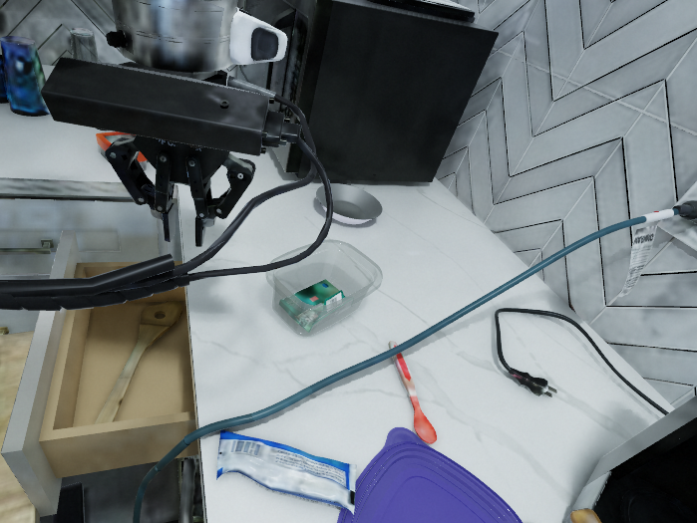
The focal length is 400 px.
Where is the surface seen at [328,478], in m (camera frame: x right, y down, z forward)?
(-0.026, 0.204, 0.362)

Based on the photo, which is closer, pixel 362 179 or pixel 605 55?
pixel 605 55

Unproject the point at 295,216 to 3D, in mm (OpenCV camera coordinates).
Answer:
(-115, -82, 737)

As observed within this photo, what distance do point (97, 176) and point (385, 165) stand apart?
0.580 m

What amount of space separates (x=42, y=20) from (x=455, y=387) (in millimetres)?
1299

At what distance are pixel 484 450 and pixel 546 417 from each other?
4.59 inches

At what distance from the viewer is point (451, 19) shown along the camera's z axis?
2.680 ft

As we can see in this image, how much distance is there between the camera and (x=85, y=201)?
2.217 feet

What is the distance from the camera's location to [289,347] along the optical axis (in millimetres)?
491

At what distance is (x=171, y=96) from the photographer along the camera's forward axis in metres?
0.240

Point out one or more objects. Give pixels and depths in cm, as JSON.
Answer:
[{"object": "purple lid", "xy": [418, 507], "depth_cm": 38.1}]

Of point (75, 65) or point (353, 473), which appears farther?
point (353, 473)

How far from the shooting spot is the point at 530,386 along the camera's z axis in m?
0.549

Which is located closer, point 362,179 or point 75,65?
point 75,65

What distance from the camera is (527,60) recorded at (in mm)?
823

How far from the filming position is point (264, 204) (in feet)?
2.431

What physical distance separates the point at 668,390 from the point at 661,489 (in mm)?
226

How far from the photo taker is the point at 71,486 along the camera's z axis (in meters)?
0.902
